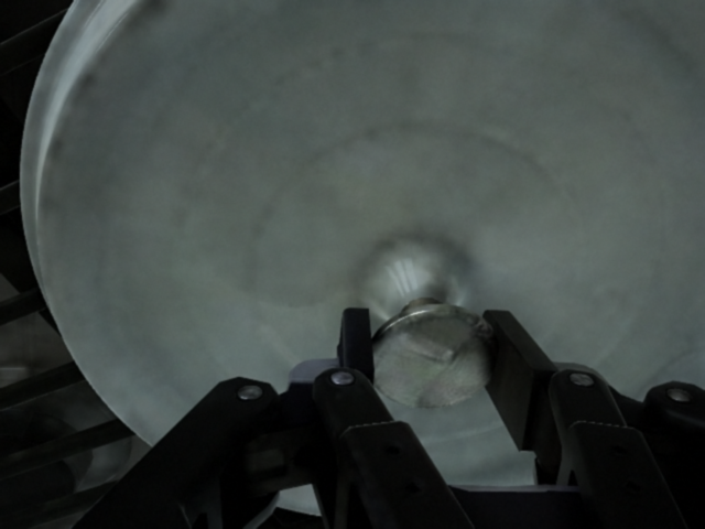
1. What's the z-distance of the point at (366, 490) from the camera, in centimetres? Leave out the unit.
9.1
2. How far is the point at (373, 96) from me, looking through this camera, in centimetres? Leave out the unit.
15.6
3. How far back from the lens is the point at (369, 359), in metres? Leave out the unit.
0.139
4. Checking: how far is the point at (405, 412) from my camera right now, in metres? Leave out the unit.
0.222
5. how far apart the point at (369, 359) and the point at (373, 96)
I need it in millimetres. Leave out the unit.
67
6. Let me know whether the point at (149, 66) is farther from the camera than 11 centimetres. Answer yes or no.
yes
